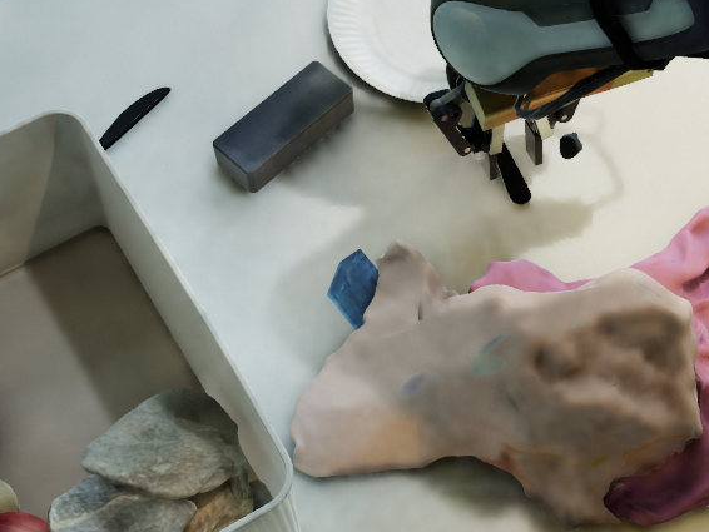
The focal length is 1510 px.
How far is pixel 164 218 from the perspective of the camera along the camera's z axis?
1.304 metres

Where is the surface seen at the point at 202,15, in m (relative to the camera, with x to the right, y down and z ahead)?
(-0.143, -0.235, 1.418)

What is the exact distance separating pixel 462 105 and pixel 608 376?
1.120ft

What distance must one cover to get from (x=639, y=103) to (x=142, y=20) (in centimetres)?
46.8

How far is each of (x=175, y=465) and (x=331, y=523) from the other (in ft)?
0.470

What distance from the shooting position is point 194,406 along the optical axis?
112.5 cm

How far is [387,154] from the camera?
52.09 inches

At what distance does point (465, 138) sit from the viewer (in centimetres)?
122.8

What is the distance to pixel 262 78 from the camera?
1.376 meters

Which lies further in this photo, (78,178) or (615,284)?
(78,178)

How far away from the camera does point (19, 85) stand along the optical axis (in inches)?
54.71

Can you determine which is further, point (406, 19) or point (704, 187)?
point (406, 19)

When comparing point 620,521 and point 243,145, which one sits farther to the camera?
point 243,145

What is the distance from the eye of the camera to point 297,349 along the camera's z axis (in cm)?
123.0

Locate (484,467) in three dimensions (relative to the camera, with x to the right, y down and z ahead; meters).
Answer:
(0.100, 0.156, 1.166)

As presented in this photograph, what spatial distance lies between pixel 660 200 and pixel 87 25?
21.94 inches

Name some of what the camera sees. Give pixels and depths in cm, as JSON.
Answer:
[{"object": "black plastic knife", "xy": [148, 99], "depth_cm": 136.8}, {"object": "beige pink cloth", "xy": [608, 341], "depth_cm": 111.3}, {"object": "dark grey rectangular block", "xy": [288, 139], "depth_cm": 130.0}]

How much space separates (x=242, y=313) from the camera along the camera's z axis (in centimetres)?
125.0
